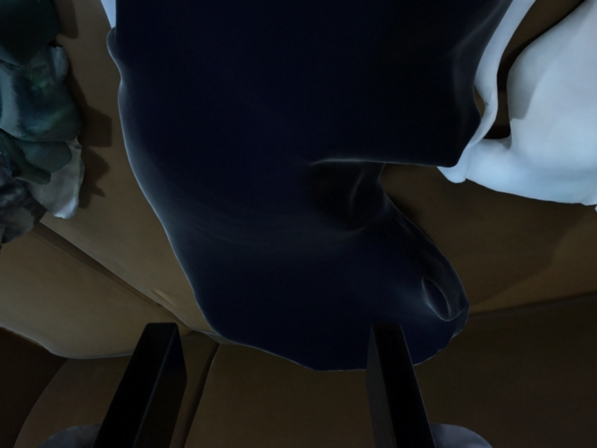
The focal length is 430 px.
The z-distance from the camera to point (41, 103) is 27 cm.
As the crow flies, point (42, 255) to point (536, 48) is 57 cm.
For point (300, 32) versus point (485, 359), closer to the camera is point (300, 32).
